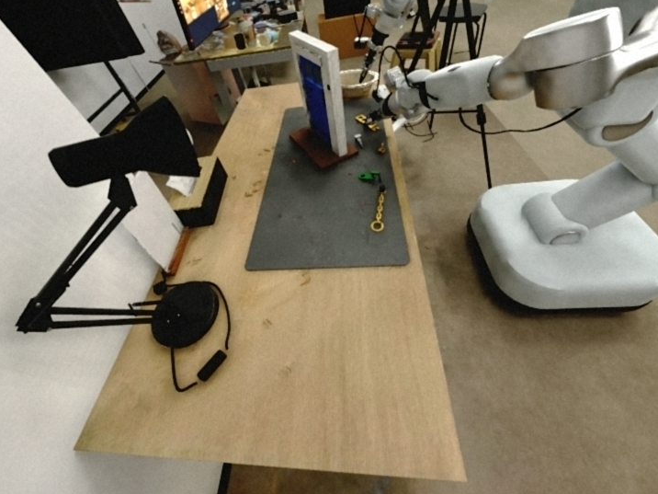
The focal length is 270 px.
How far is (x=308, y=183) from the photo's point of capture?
0.830 meters

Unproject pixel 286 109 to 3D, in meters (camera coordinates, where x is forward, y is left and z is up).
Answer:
(1.112, 0.193, 0.620)

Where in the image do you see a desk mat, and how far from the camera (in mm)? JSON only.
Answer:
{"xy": [297, 200], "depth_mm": 796}

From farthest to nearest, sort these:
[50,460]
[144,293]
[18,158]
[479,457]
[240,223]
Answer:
[479,457]
[240,223]
[144,293]
[50,460]
[18,158]

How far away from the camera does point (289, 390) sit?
53.3cm

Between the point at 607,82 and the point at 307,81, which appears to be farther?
the point at 307,81

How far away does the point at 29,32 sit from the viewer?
50.5cm

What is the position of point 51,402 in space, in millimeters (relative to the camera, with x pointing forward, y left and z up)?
(481, 468, -248)

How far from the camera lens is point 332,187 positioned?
0.808 m

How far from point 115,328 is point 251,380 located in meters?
0.323

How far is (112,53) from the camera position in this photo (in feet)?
1.767

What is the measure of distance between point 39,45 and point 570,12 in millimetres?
1259

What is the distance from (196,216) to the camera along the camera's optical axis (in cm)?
74.6

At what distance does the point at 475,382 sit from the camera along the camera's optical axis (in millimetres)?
1164

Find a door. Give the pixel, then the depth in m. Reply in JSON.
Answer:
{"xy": [318, 118], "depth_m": 0.869}

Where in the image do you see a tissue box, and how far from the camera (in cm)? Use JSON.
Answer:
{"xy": [213, 202], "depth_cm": 78.8}

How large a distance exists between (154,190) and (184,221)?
13.7 centimetres

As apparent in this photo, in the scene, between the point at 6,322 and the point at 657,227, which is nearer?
the point at 6,322

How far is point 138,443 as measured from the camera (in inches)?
20.32

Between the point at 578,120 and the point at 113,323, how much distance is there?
114.4 centimetres
